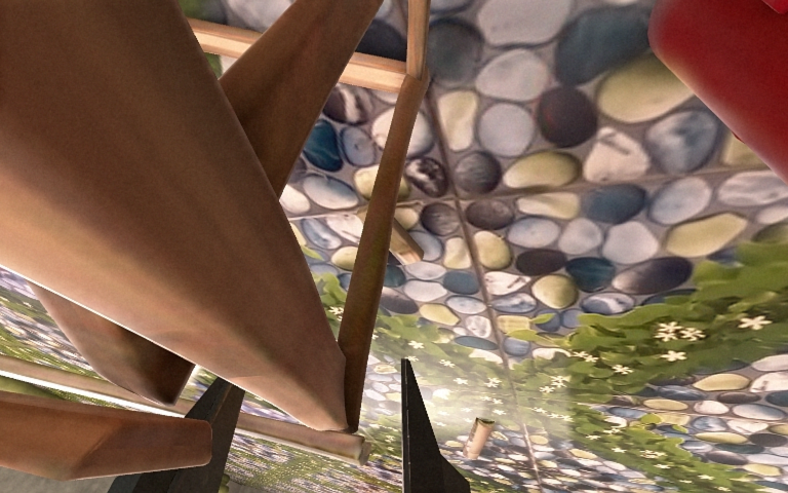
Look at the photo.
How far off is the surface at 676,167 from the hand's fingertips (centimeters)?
~27.5 centimeters.
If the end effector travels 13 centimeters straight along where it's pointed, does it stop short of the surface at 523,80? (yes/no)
Yes.
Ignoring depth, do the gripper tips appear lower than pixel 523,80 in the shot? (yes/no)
Yes.
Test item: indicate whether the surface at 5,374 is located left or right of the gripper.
Left.
